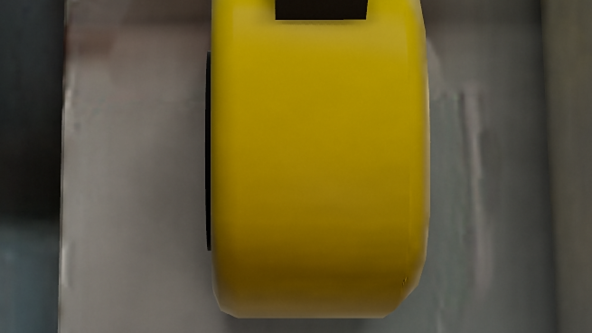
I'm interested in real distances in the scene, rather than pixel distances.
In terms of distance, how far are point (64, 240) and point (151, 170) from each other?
2.2 centimetres

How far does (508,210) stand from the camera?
19.1cm

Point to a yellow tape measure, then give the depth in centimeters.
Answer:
(277, 149), 13.3 centimeters

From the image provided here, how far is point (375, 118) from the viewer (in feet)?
0.442

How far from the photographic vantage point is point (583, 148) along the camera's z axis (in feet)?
0.572

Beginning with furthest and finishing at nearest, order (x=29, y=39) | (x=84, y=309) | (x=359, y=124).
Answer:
1. (x=29, y=39)
2. (x=84, y=309)
3. (x=359, y=124)

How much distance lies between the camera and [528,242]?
0.191 meters

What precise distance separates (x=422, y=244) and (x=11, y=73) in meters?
0.110

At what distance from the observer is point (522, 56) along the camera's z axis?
195 mm

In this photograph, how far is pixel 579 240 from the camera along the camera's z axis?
176 mm

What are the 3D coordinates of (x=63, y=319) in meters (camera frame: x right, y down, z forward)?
(-0.046, 0.030, 0.183)

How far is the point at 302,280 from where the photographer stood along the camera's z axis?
0.453ft

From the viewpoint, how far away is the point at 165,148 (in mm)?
188

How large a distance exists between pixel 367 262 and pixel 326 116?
22 millimetres

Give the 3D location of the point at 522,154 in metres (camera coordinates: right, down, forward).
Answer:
(0.045, -0.002, 0.193)

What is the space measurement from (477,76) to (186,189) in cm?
6.3

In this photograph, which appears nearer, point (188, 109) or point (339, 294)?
point (339, 294)

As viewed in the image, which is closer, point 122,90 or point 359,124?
point 359,124
